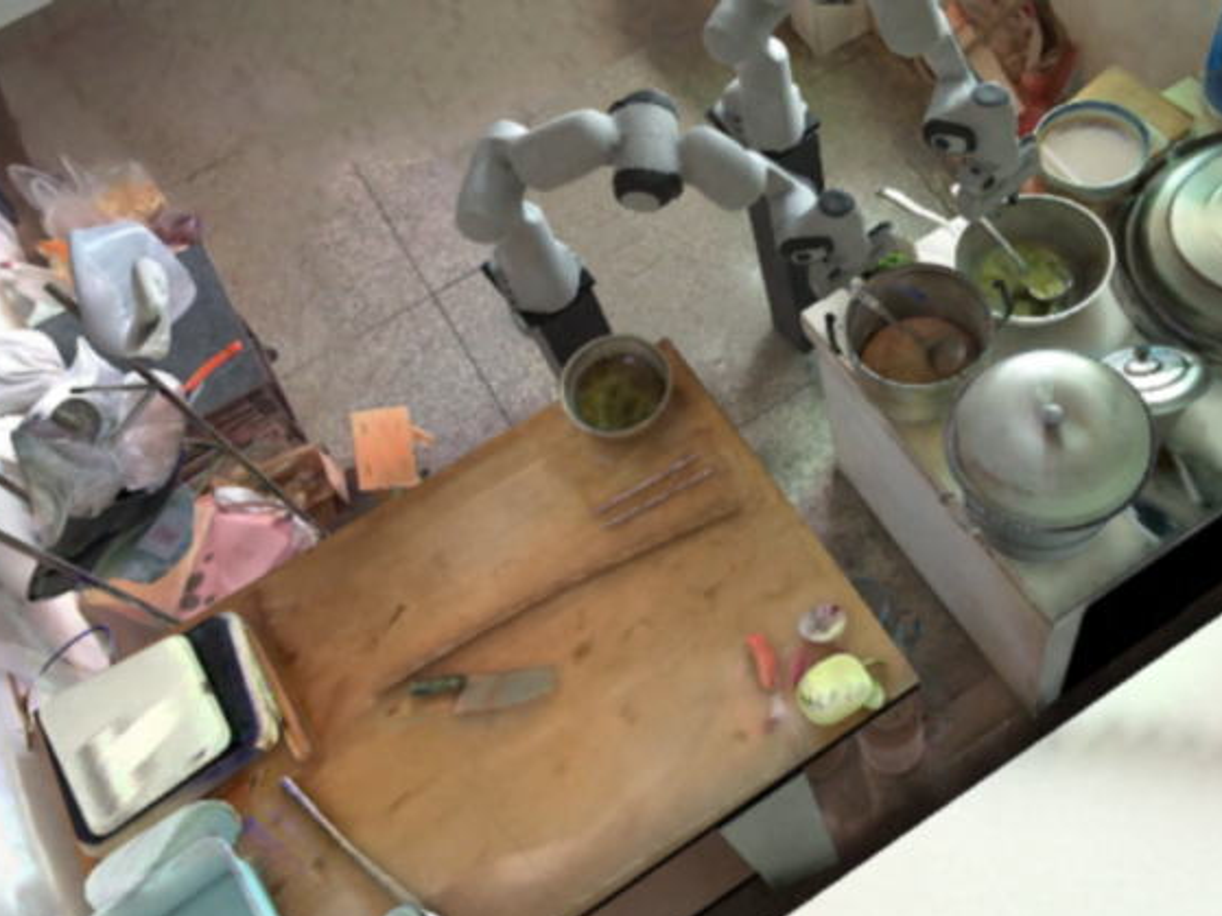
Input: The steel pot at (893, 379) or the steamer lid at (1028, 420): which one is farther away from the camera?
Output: the steel pot
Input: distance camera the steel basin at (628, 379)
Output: approximately 2.34 meters
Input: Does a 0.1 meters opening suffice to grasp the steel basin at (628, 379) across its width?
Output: no
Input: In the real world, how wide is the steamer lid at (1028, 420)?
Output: approximately 0.33 meters
